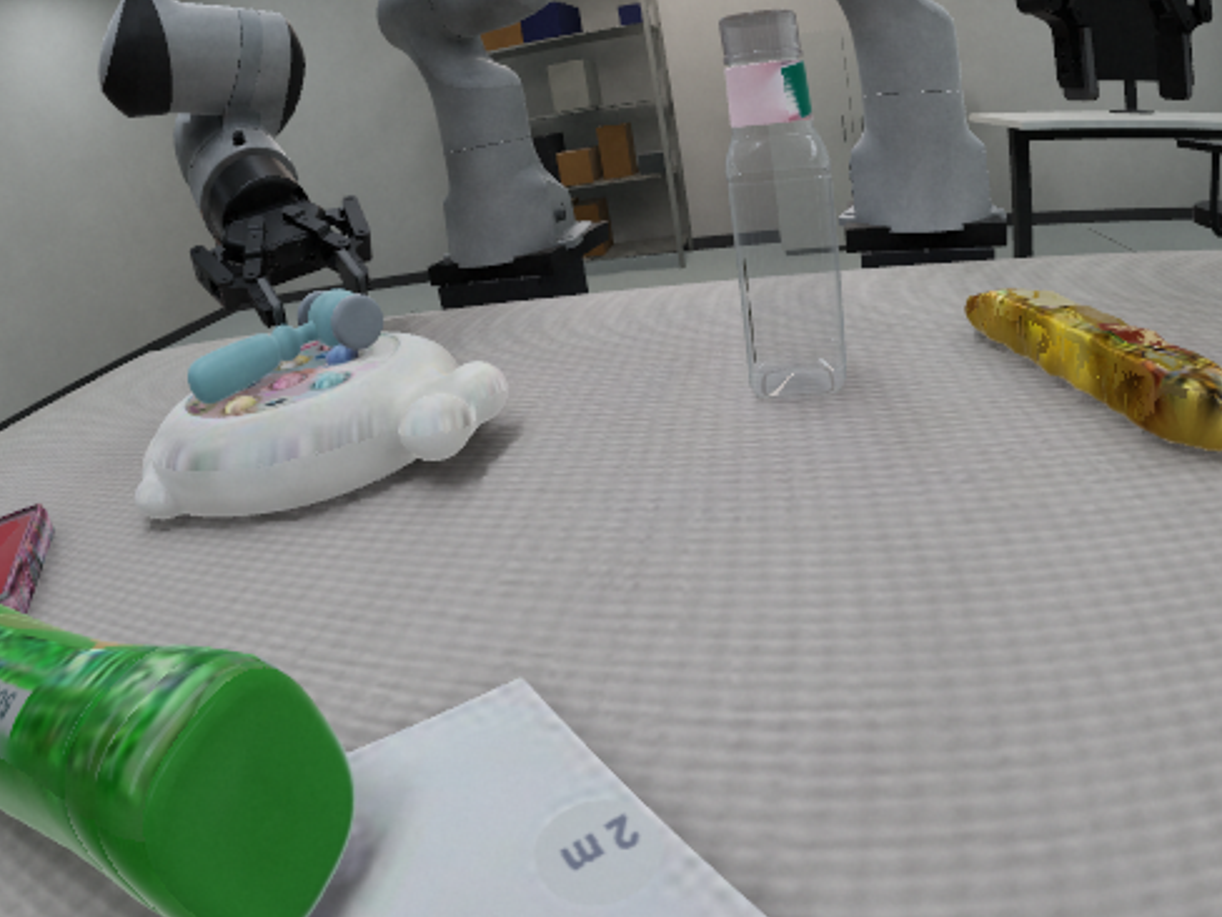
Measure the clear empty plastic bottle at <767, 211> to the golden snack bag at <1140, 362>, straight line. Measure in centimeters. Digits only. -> 20.3
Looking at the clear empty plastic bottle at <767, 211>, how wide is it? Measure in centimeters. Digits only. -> 5.4
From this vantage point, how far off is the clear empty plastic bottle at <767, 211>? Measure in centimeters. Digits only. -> 36.4
